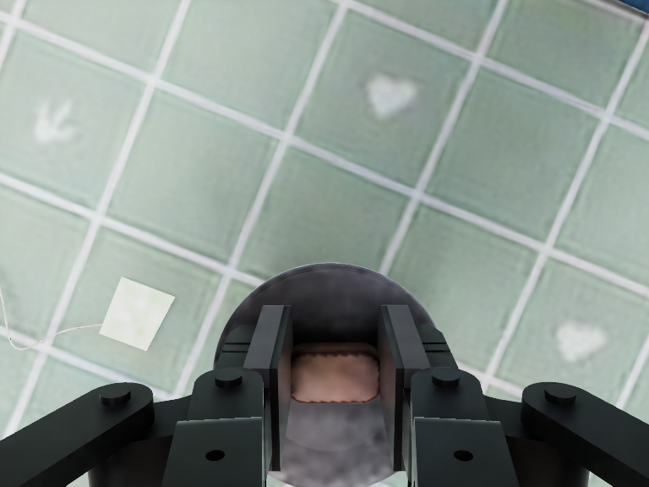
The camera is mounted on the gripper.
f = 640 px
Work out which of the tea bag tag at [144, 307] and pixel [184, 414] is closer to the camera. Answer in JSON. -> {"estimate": "pixel [184, 414]"}
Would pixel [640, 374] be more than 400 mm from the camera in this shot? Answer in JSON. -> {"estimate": false}
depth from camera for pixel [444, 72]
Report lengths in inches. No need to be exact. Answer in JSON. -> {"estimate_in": 9}
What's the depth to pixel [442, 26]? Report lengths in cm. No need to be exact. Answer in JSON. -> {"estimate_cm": 22}
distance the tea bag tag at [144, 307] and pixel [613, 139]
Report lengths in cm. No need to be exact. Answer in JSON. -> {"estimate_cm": 17}
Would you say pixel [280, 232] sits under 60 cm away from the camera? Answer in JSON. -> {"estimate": true}
